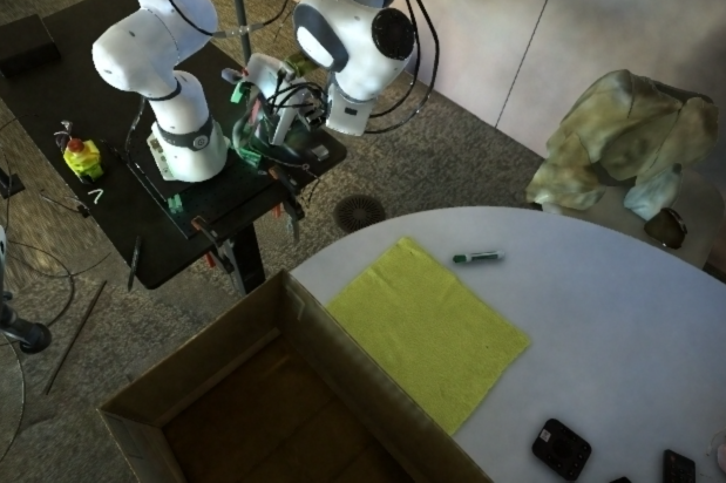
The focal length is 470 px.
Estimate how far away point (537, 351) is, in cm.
99.1
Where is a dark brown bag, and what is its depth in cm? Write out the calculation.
Location: (666, 232)
Edge pixels: (654, 215), (682, 243)
Apparent span = √((682 - 654)² + (243 - 215)²) = 40 px
True span ≈ 11.0 cm
Depth = focal length · true span / apparent span = 470 · 11.0 / 40 = 129.2 cm
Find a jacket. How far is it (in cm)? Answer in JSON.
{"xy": [615, 124], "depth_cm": 119.8}
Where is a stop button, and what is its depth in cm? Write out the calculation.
Location: (79, 152)
Edge pixels: (70, 140), (100, 177)
Apparent span = √((100 - 70)² + (177 - 140)²) = 48 px
True span ≈ 11.1 cm
Depth = focal length · true span / apparent span = 470 · 11.1 / 48 = 108.7 cm
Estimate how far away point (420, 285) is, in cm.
108.7
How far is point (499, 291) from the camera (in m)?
1.072
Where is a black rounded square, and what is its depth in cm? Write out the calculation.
Location: (550, 442)
Edge pixels: (548, 467), (574, 432)
Apparent span = √((574 - 548)² + (467 - 432)²) = 44 px
True span ≈ 8.5 cm
Depth = focal length · true span / apparent span = 470 · 8.5 / 44 = 90.8 cm
